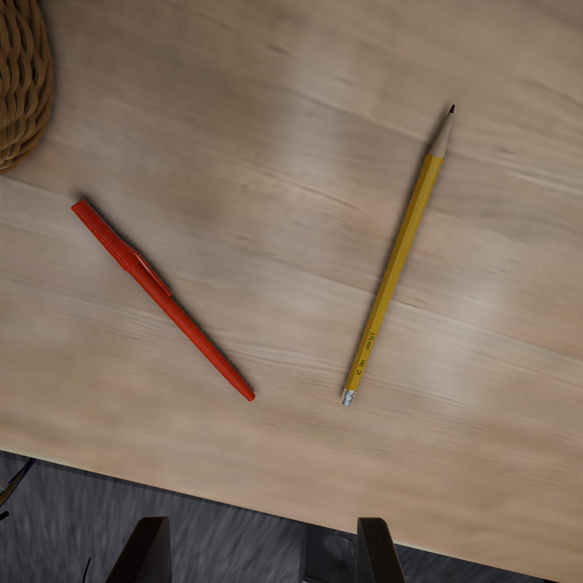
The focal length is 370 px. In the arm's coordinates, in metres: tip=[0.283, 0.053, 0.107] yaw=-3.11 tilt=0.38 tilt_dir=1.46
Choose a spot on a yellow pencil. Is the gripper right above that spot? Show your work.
Yellow pencil: pixel (386, 285)
Where the gripper would land: (290, 285)
Offset right in the picture ≈ 0.050 m
Offset up in the picture ≈ 0.006 m
Picture right, in the arm's axes = (cos(yaw), sin(yaw)) = (cos(-3.11), sin(-3.11)) = (-1.000, -0.032)
Picture up, in the arm's axes = (-sin(yaw), cos(yaw)) = (0.032, -1.000)
Move = offset right × picture right + offset up × picture up = 0.050 × (-1.000, -0.032) + 0.006 × (0.032, -1.000) = (-0.050, -0.008) m
Goal = tip + move = (0.283, 0.053) + (-0.050, -0.008) = (0.233, 0.045) m
Length of the move = √((-0.050)² + (-0.008)²) = 0.051 m
Lined up (within 0.02 m)? 0.051 ≥ 0.02, so no
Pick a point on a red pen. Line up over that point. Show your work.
Red pen: pixel (240, 384)
Where the gripper would land: (290, 285)
Offset right in the picture ≈ -0.032 m
Offset up in the picture ≈ -0.069 m
Picture right, in the arm's axes = (cos(yaw), sin(yaw)) = (cos(-3.11), sin(-3.11)) = (-1.000, -0.032)
Picture up, in the arm's axes = (-sin(yaw), cos(yaw)) = (0.032, -1.000)
Move = offset right × picture right + offset up × picture up = -0.032 × (-1.000, -0.032) + (-0.069) × (0.032, -1.000) = (0.030, 0.070) m
Goal = tip + move = (0.283, 0.053) + (0.030, 0.070) = (0.313, 0.123) m
Length of the move = √(0.030² + 0.070²) = 0.076 m
Already lined up (within 0.02 m)? 0.076 ≥ 0.02, so no
